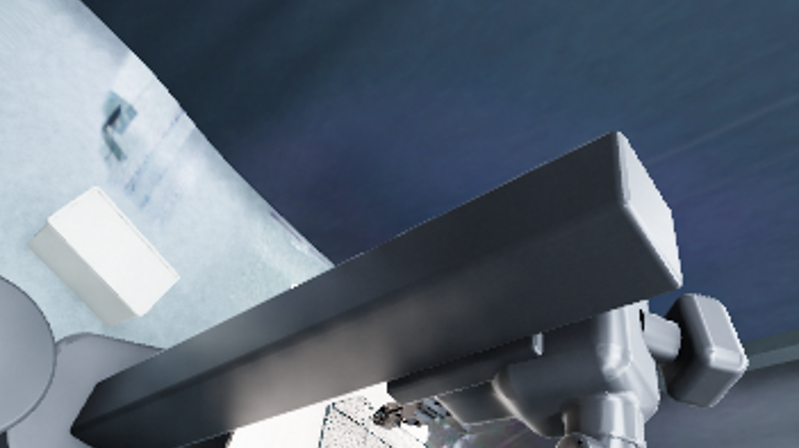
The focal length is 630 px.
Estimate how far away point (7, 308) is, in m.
1.248
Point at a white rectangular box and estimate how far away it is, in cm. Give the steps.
Location: (101, 271)
Edges: (58, 211), (152, 305)
Apparent size = √((152 − 58)² + (305 − 211)²) = 133 px
Actual size ≈ 35.0 cm
Distance from the camera = focal length × actual size ÷ apparent size = 630 × 35.0 ÷ 133 = 165.8 cm
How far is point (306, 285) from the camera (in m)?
1.070
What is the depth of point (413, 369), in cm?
97.6
